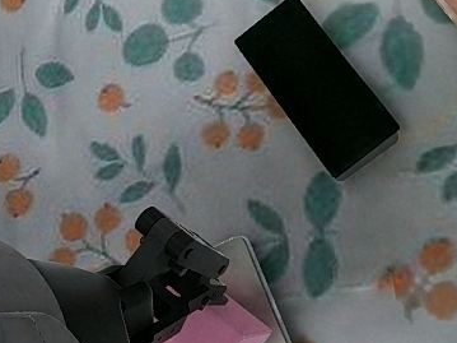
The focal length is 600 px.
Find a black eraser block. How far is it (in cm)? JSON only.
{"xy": [283, 52], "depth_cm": 37.2}
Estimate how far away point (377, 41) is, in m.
0.385
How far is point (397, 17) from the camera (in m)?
0.383
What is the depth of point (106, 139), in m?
0.429
